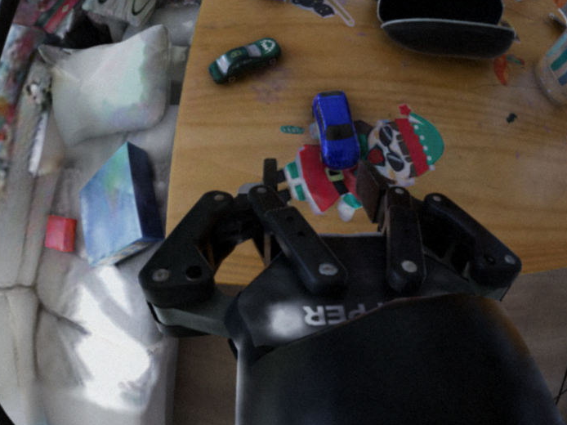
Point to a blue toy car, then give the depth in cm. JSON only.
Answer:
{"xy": [346, 154], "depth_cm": 21.9}

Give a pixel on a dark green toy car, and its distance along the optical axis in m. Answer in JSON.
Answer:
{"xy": [265, 50], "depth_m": 0.238}

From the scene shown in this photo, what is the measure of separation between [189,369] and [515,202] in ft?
4.334

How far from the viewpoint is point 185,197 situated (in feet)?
0.791

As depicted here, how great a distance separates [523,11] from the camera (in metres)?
0.247

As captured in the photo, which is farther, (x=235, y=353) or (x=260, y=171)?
(x=260, y=171)

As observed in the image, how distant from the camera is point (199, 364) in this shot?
1.117 m

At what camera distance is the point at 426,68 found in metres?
0.243

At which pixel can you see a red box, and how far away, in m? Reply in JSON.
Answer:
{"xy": [57, 225], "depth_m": 0.806}

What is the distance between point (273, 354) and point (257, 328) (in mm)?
19

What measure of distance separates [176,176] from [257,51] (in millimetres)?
140

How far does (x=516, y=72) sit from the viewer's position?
237 millimetres

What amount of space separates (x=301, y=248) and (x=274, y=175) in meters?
0.065

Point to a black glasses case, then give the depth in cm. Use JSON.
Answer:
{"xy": [416, 24], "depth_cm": 19.9}

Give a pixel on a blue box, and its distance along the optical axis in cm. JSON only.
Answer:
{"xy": [133, 208], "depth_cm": 72.2}

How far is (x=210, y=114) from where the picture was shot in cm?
24.9

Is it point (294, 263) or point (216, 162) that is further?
point (216, 162)

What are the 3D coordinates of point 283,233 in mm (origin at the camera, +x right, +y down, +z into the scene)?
(0, 7, 92)

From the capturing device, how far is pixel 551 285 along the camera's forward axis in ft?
3.427

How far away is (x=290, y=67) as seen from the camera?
0.250 meters

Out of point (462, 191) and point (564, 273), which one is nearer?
point (462, 191)

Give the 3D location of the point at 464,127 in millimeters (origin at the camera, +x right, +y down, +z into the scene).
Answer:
(177, -81, 233)
